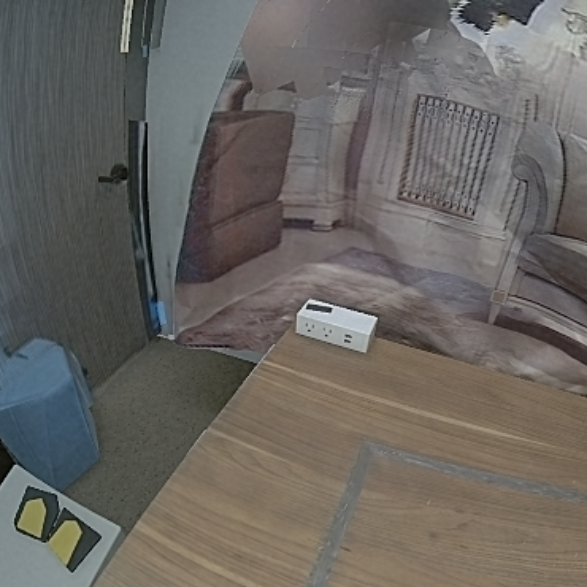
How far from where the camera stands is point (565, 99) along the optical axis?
400 millimetres

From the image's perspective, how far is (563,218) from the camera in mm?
472

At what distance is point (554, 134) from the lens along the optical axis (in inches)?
16.70

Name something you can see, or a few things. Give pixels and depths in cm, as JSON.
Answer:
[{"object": "blue box", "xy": [29, 424], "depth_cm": 103.3}, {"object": "white box", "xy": [343, 324], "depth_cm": 66.6}, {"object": "yellow grey slab", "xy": [69, 530], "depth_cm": 78.3}]

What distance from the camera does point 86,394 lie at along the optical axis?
5.156 feet

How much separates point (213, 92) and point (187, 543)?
1590 millimetres

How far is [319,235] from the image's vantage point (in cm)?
70.2

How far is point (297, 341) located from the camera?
690 millimetres

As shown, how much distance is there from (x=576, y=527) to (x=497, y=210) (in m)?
0.519

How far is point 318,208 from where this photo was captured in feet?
2.249

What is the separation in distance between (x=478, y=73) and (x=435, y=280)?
369 mm

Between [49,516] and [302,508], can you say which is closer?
[302,508]

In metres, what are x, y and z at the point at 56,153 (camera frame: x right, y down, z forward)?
(-0.928, -0.551, 1.197)

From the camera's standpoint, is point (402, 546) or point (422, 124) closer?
point (402, 546)

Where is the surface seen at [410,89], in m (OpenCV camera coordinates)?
(0.177, -0.348, 0.546)

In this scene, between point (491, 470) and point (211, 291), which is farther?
point (211, 291)

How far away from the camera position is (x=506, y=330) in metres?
0.628

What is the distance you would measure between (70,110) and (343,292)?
1.311m
